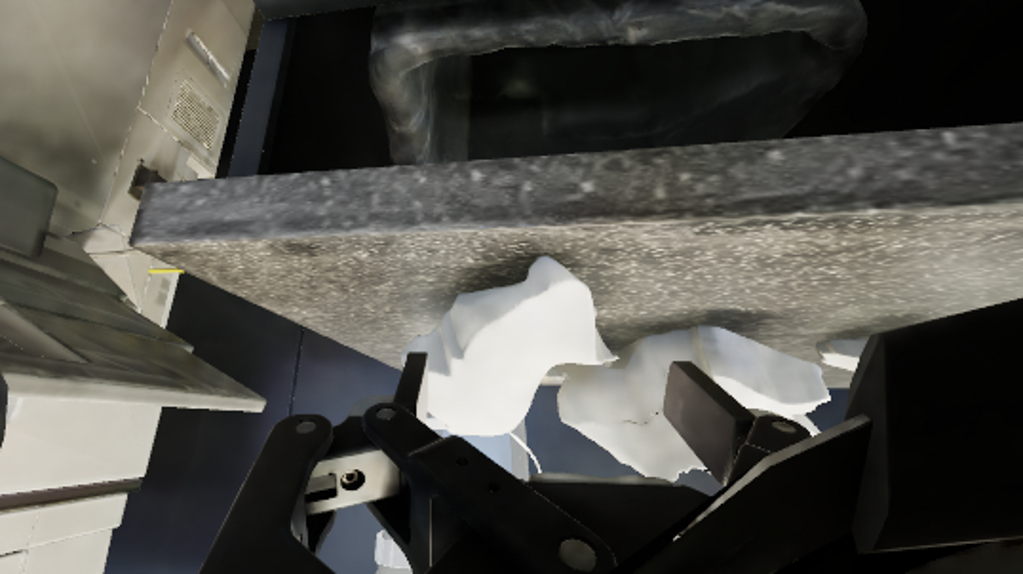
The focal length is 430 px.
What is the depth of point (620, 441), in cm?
29.1
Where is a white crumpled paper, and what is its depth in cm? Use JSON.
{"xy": [499, 343], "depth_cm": 20.3}
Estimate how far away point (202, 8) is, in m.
0.708
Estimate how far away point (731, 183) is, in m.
0.169
